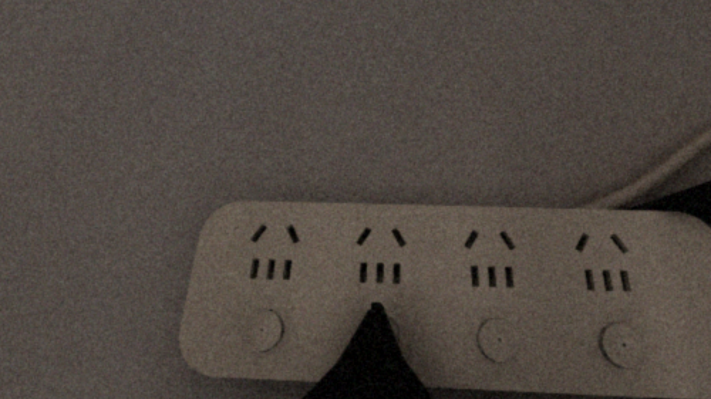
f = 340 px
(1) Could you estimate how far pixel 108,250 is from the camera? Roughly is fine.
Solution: Around 17 cm.
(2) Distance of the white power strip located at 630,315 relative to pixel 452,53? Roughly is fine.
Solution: Around 16 cm.
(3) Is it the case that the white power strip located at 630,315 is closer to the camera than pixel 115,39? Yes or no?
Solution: Yes.
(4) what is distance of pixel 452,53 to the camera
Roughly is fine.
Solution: Around 20 cm.
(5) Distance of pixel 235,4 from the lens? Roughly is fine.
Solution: Around 23 cm.
